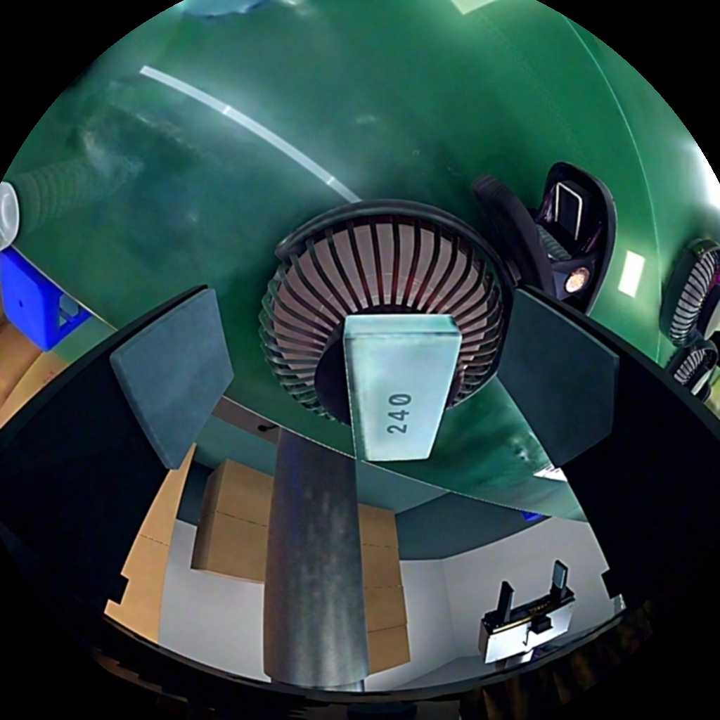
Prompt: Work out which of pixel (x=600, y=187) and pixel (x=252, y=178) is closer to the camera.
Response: pixel (x=600, y=187)

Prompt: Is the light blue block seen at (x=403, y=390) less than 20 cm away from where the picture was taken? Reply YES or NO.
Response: YES

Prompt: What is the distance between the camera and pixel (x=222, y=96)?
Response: approx. 8.5 cm

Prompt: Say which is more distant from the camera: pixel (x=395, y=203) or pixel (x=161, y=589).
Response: pixel (x=161, y=589)

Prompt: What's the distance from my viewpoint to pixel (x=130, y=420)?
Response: approx. 3.7 cm

